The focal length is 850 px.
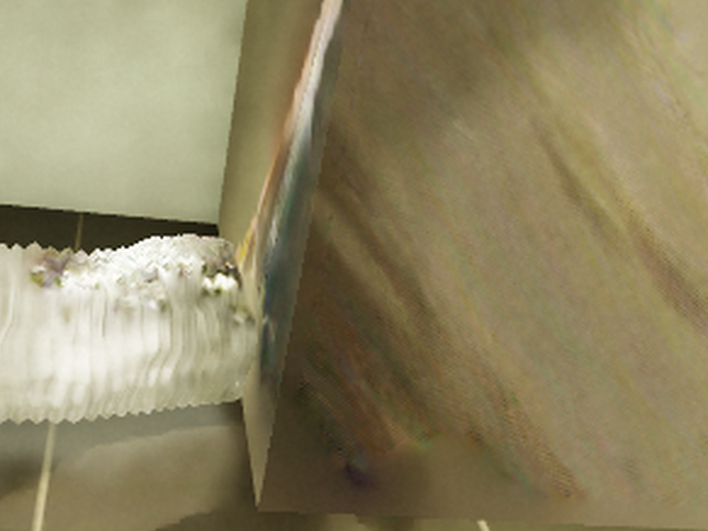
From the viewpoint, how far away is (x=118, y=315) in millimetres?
904

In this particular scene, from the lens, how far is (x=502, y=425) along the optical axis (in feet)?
3.145

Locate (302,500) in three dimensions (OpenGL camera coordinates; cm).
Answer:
(-6.2, -25.4, -96.0)

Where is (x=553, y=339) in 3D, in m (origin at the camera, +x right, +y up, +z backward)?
(0.193, -0.071, -0.913)

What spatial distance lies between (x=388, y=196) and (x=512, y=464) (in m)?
0.366

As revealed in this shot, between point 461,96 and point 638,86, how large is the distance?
158 millimetres

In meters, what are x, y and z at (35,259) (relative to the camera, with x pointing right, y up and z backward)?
(-0.356, 0.006, -0.907)

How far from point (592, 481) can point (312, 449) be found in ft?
1.054

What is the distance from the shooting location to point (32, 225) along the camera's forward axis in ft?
4.533

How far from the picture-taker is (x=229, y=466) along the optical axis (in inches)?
39.53

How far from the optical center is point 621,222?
85.8 cm

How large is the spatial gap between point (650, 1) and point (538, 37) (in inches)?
3.77

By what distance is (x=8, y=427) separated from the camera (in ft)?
3.170

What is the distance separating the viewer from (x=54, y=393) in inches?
35.38

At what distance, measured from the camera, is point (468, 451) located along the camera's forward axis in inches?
38.15

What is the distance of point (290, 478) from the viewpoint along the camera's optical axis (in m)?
0.941
